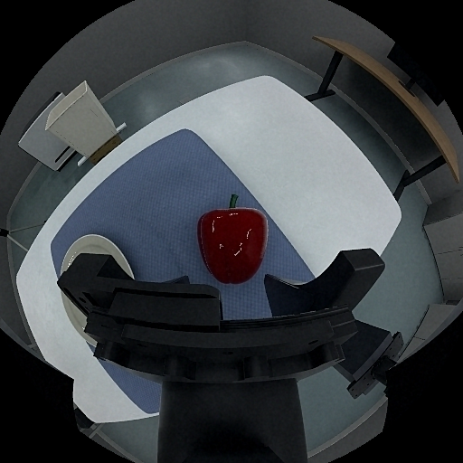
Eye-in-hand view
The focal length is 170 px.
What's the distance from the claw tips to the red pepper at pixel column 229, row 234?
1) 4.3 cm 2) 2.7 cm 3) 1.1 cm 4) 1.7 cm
1)
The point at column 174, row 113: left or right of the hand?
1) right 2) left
2)
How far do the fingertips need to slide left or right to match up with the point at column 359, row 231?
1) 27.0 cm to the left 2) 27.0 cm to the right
2)
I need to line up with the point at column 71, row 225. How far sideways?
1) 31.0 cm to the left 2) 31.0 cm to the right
1)
